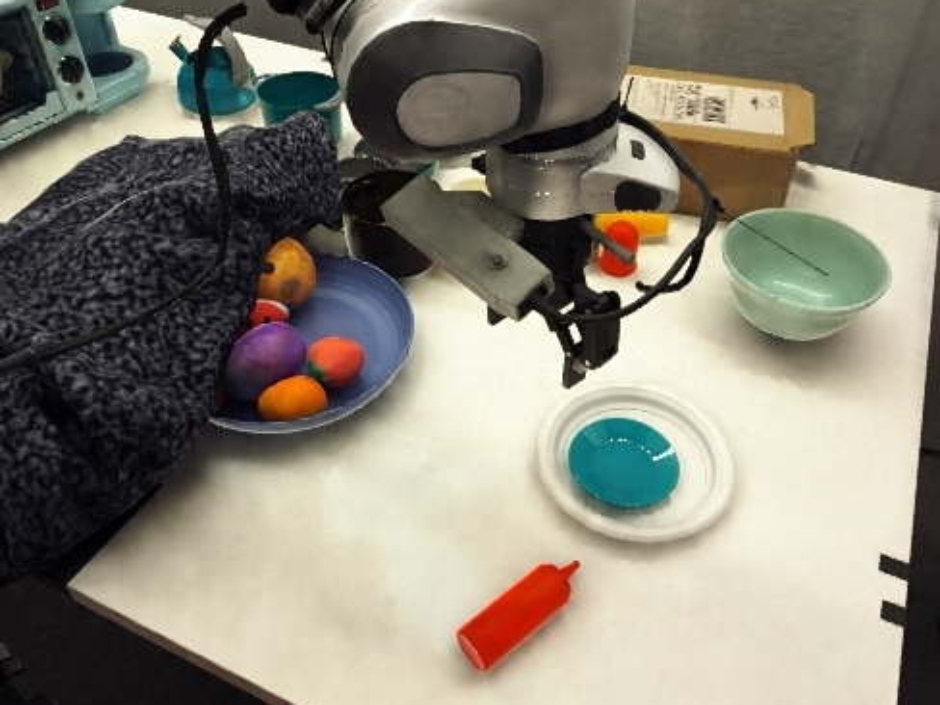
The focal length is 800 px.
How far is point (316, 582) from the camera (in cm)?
63.2
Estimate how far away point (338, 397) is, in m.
0.770
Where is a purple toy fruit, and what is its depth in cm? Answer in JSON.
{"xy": [272, 349], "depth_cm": 72.9}
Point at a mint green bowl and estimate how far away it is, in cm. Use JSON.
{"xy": [781, 286], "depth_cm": 89.3}
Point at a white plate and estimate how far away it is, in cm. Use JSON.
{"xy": [715, 478], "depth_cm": 69.7}
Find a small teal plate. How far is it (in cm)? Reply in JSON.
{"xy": [634, 478], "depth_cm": 70.5}
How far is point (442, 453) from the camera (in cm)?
72.9
